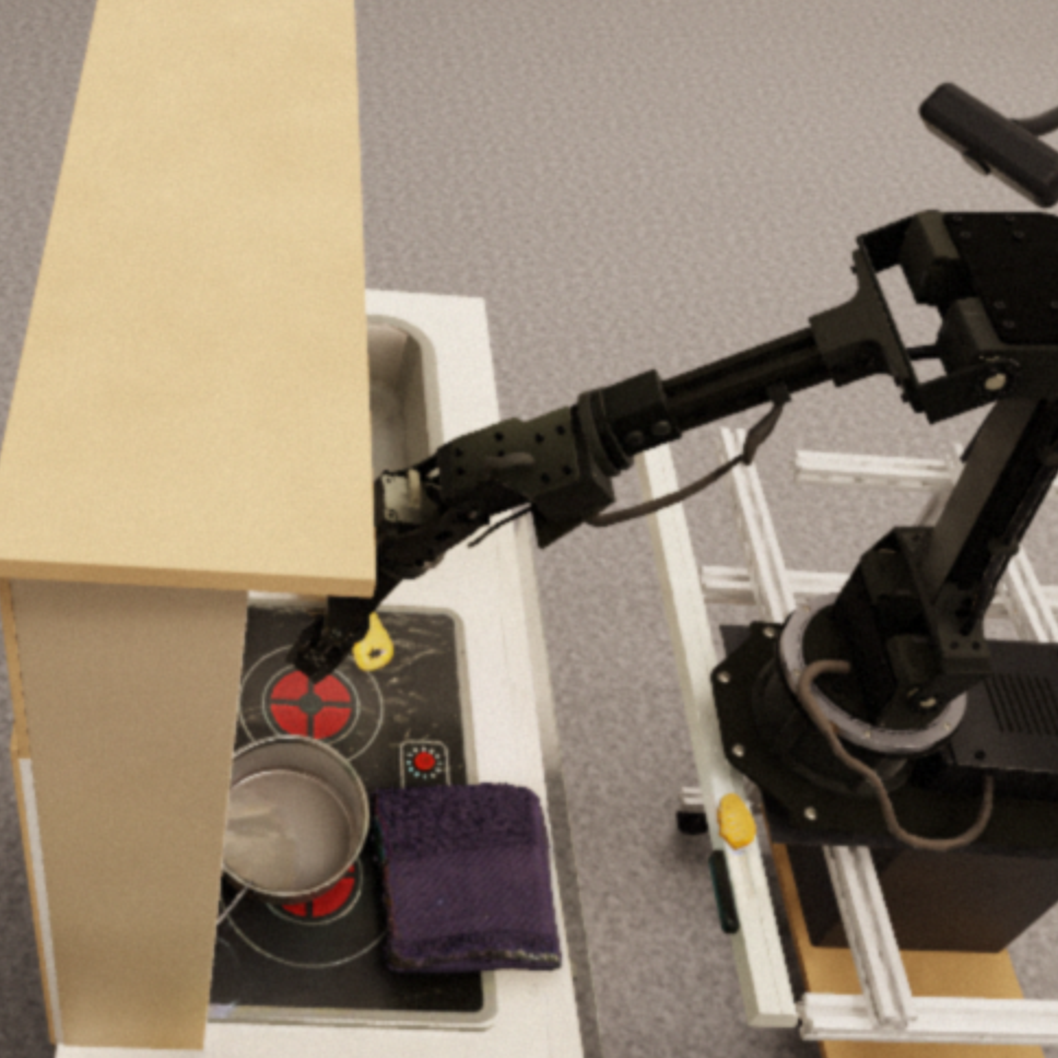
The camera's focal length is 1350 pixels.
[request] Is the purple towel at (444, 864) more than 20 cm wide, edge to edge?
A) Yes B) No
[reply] B)
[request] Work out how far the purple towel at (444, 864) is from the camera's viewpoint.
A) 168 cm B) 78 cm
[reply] B)
